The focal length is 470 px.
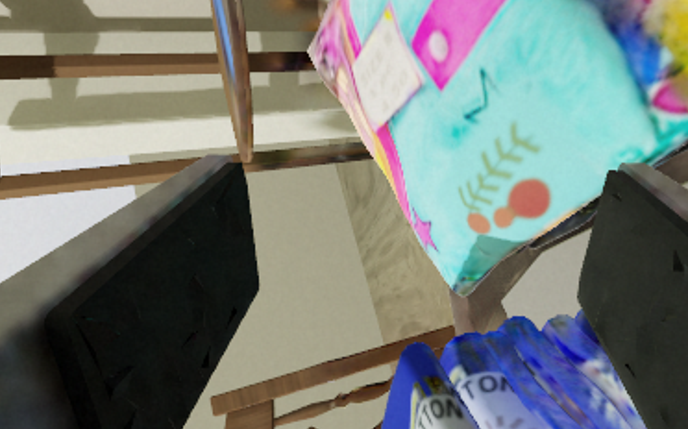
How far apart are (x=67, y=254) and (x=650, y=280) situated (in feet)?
0.212

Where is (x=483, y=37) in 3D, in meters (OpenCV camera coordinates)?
(0.053, -0.064, 0.181)

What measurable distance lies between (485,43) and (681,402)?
0.160m

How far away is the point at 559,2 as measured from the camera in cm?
16.0

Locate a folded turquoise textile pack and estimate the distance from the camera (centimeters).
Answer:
(485, 137), 19.7 centimeters

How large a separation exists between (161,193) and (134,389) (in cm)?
2.5

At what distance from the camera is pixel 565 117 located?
166mm

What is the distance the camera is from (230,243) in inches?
2.82

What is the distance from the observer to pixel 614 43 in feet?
0.500

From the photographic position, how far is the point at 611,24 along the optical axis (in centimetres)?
15.2

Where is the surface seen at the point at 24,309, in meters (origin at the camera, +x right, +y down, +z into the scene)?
(-0.025, 0.008, 0.039)

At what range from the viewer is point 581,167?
168 mm

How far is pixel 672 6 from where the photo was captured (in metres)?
0.141

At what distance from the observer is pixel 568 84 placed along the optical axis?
163 millimetres

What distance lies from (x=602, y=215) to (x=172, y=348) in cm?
6.4
